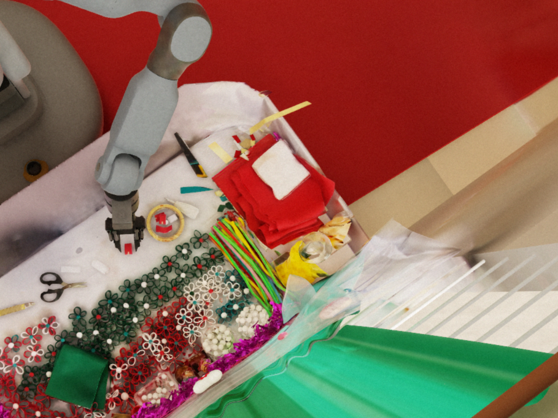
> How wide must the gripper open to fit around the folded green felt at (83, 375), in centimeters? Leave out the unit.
13
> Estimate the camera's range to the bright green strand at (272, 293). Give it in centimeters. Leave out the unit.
208
